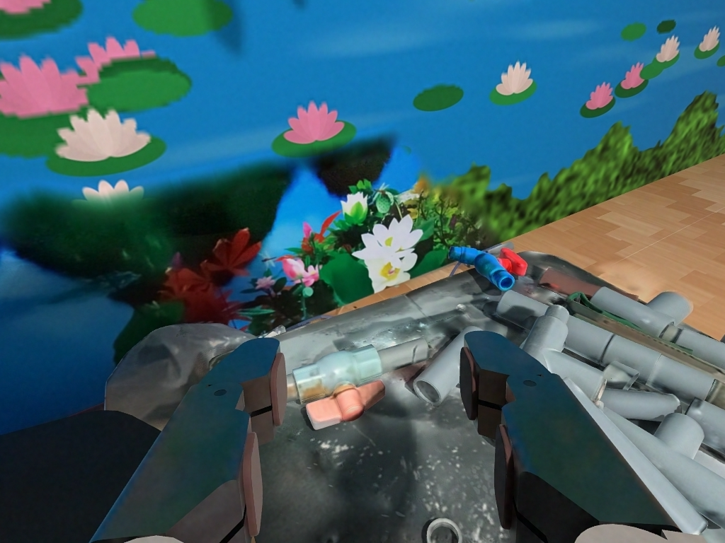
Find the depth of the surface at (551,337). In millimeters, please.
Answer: 308 millimeters
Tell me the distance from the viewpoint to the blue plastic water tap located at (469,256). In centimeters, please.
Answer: 47.5 centimeters
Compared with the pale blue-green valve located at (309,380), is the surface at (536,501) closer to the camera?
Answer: yep
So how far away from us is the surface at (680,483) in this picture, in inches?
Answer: 9.4 inches
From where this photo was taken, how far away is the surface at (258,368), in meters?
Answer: 0.182 meters
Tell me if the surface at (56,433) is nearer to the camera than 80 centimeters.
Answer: yep
